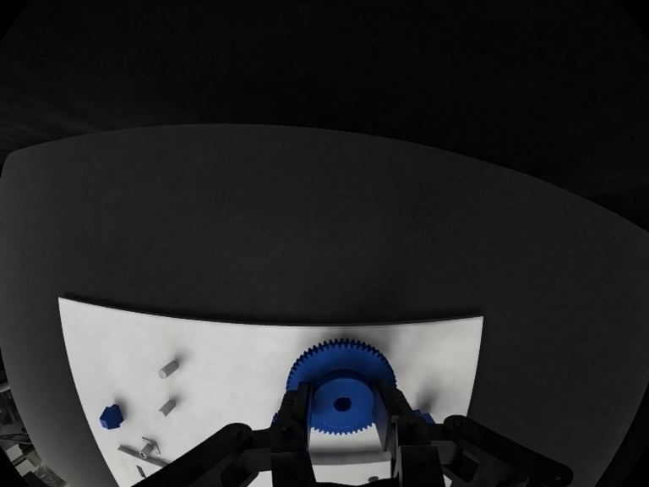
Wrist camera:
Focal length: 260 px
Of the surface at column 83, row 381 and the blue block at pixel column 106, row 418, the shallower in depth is the blue block at pixel column 106, row 418.
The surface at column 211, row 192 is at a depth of 6.8 inches.
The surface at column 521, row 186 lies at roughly 6.8 inches from the camera.
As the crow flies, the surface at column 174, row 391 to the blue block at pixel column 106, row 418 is 3.4 inches.
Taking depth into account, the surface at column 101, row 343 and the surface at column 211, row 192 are 6.8 inches apart.
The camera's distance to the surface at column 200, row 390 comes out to 6.4 inches.
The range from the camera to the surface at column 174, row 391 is 6.4 inches.
